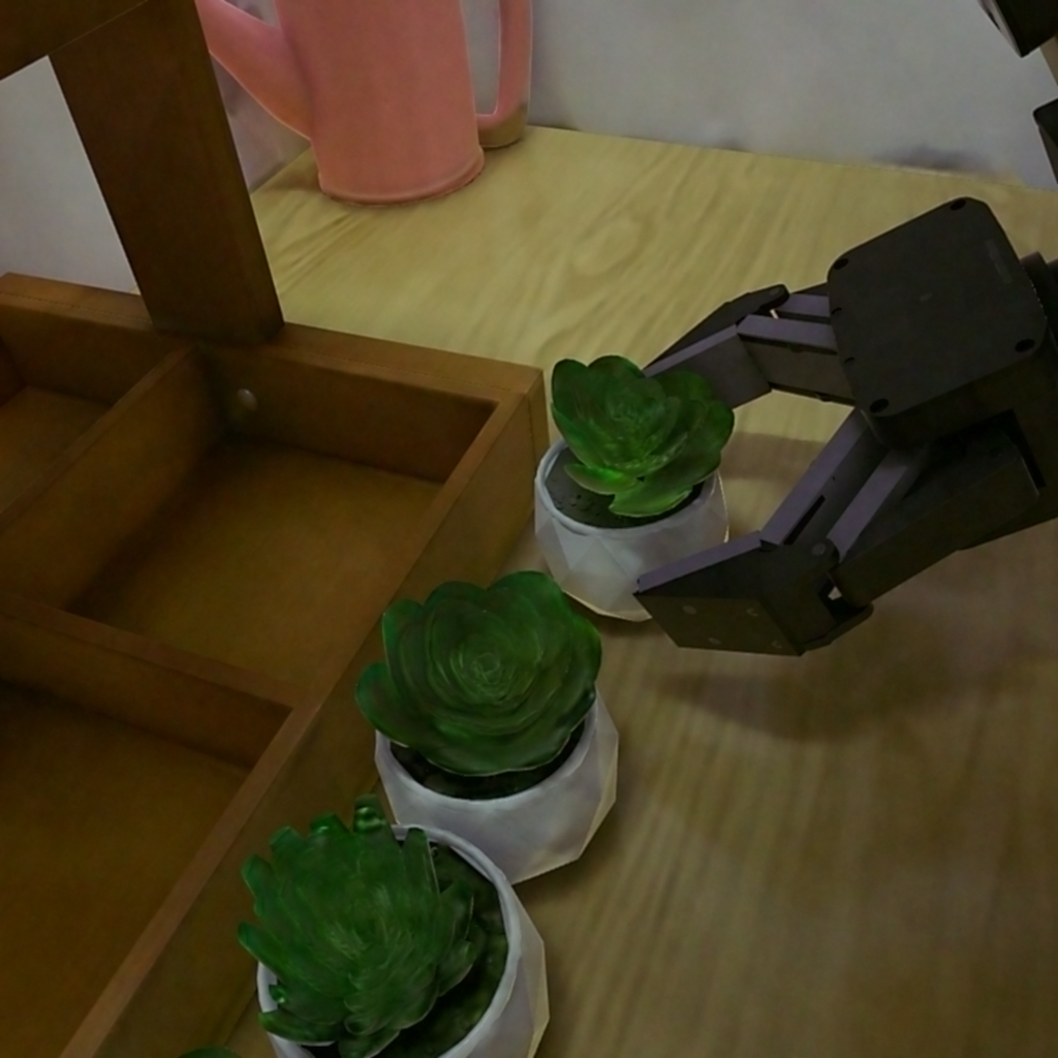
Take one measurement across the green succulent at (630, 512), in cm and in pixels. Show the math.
Physical size ≈ 7.6 cm
Endpoints: (613, 616), (653, 376)
Apparent size = sqrt((653 - 613)^2 + (616 - 376)^2) = 243 px
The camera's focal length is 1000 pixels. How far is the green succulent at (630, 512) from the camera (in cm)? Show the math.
Depth = focal length * physical size / apparent size = 1000 * 7.6 / 243 = 31.3 cm
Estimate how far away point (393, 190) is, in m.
0.551
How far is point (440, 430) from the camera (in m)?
0.360
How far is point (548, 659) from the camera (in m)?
0.249
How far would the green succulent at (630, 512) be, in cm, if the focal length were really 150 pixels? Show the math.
Depth = focal length * physical size / apparent size = 150 * 7.6 / 243 = 4.7 cm
